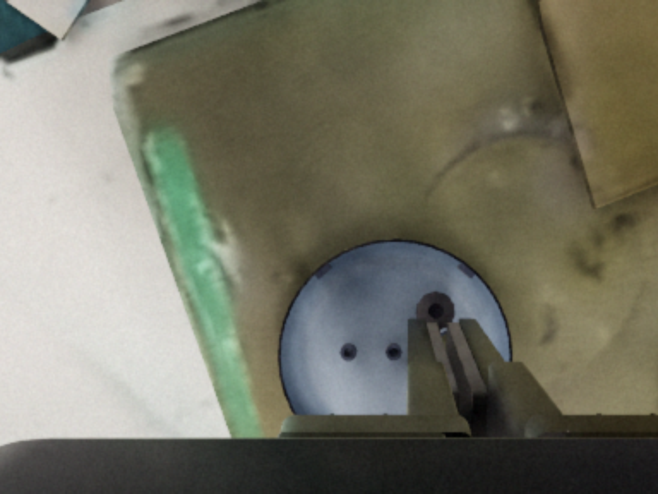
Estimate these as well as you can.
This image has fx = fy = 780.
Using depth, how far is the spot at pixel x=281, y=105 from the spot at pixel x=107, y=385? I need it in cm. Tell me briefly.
It comes to 10cm.
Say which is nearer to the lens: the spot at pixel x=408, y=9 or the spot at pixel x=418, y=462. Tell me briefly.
The spot at pixel x=418, y=462 is the nearer one.
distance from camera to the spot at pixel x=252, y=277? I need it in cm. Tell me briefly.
Around 23cm.
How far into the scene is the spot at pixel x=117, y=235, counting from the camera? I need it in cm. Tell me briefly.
It's about 24cm away.
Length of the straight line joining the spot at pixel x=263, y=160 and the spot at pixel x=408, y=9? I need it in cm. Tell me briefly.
My estimate is 6cm.
